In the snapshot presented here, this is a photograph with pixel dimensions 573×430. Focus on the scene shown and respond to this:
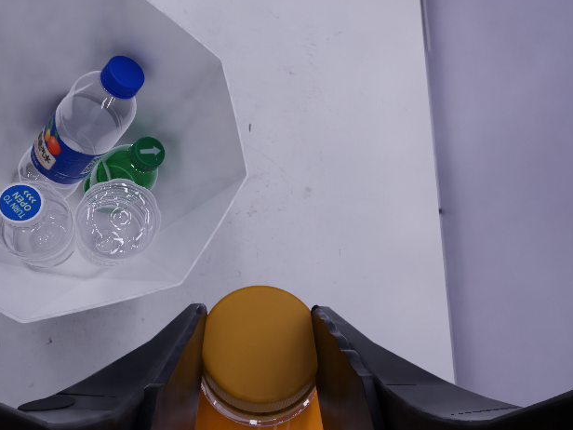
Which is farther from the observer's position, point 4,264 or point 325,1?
point 325,1

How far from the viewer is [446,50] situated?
796 millimetres

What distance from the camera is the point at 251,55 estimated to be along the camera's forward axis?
64.7 centimetres

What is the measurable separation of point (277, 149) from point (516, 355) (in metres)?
0.458

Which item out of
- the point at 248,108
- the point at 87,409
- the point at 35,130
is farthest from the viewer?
the point at 248,108

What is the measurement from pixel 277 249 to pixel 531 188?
37.8 centimetres

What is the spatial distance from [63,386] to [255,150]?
382mm

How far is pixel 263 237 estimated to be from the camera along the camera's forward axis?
60.5 centimetres

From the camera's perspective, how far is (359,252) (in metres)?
0.673

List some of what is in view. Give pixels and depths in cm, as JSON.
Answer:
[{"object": "clear plastic bottle", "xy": [89, 140], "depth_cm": 36.2}]

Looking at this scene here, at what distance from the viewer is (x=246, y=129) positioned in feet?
2.038

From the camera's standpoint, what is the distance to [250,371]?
0.127m

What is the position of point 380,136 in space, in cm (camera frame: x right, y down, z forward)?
(16.1, -13.5, 73.3)

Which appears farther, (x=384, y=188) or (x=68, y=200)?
(x=384, y=188)

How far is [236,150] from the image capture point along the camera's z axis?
0.984ft

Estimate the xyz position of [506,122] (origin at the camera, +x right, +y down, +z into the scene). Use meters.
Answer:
(0.342, -0.145, 0.677)

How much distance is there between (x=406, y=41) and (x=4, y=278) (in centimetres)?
75.8

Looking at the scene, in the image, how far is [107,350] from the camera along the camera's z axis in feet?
1.618
